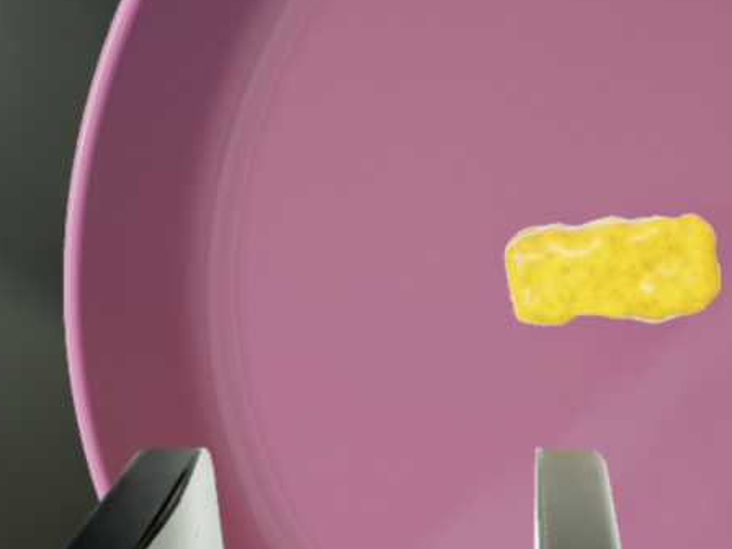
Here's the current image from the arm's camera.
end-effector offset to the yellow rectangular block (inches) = right 1.1 / up 0.7 / forward 1.7
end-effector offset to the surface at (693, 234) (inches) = right 1.5 / up 0.8 / forward 1.8
